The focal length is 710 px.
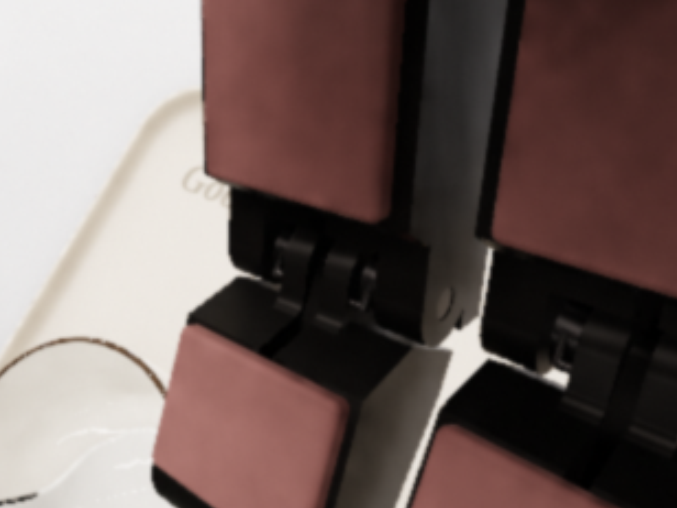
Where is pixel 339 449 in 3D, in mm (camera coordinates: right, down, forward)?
(-1, 20, 80)

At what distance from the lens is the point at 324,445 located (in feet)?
0.256

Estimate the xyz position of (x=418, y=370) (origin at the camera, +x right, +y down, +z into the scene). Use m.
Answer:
(0.008, 0.013, 0.088)

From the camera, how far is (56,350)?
0.926 ft

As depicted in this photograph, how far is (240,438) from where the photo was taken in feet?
0.273

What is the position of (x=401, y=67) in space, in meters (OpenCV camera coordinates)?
(0.005, -0.017, 0.068)

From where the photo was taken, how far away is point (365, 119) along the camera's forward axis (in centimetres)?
6.9

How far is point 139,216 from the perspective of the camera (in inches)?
14.50

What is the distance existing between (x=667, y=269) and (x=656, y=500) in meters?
0.020

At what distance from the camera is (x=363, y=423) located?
0.263 ft

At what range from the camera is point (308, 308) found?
9.1 centimetres

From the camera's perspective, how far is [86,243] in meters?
0.367

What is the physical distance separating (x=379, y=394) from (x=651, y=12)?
44 mm

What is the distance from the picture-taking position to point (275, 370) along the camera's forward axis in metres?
0.082
